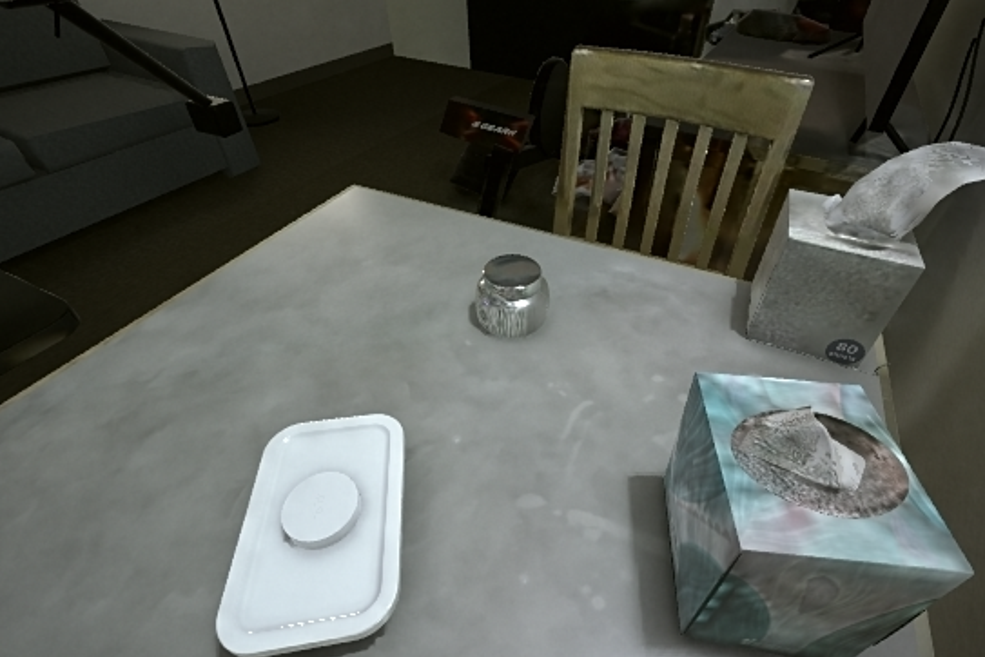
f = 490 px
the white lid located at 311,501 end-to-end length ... 6 in.
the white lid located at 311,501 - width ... 4 in.
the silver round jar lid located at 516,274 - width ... 2 in.
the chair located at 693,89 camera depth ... 35 in.
